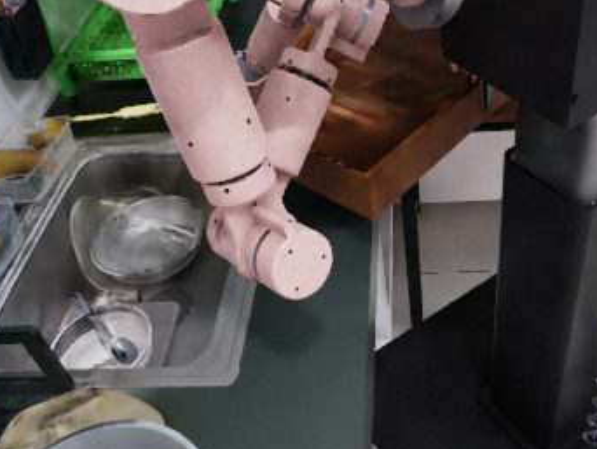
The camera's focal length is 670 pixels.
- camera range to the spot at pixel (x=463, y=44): 64.3 centimetres
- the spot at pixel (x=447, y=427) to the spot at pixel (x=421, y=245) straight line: 80.9 centimetres
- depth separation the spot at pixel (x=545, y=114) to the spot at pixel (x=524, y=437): 54.6 centimetres
